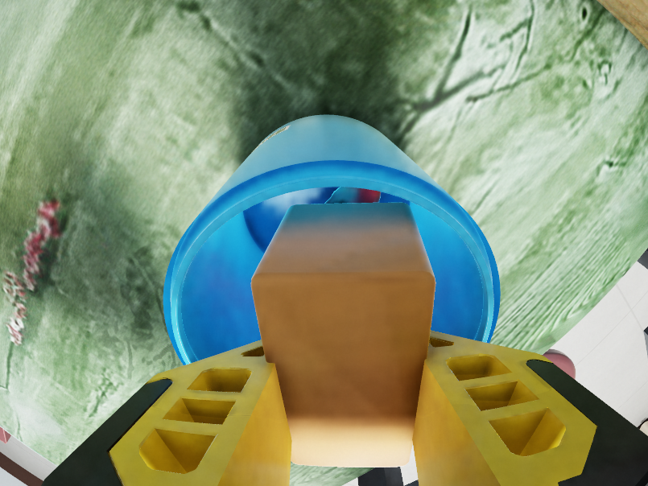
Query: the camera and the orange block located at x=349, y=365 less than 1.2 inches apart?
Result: nope
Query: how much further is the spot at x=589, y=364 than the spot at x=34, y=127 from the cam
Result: 45.5 inches
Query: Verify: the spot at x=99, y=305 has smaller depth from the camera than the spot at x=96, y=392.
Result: yep
